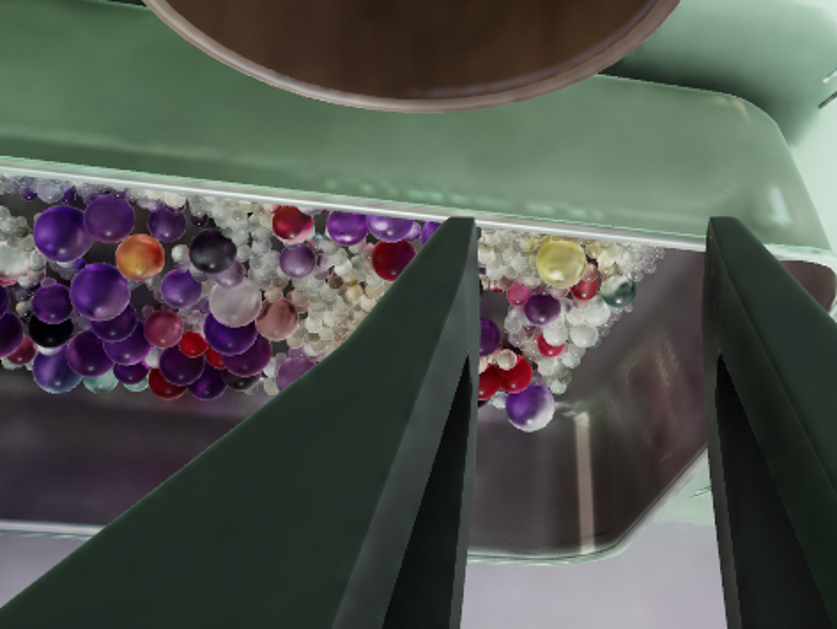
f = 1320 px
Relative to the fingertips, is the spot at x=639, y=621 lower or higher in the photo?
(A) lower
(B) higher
(A) lower
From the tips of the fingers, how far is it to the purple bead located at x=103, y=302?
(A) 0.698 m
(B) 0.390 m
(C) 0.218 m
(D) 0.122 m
(C) 0.218 m
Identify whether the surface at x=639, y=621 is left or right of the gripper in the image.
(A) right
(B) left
(A) right
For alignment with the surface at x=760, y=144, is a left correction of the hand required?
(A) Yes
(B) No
(B) No
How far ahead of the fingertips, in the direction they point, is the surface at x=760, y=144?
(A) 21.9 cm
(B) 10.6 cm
(B) 10.6 cm
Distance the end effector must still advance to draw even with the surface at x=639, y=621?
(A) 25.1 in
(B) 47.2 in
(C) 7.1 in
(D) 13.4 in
(C) 7.1 in
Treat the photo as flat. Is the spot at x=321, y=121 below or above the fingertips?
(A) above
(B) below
(A) above
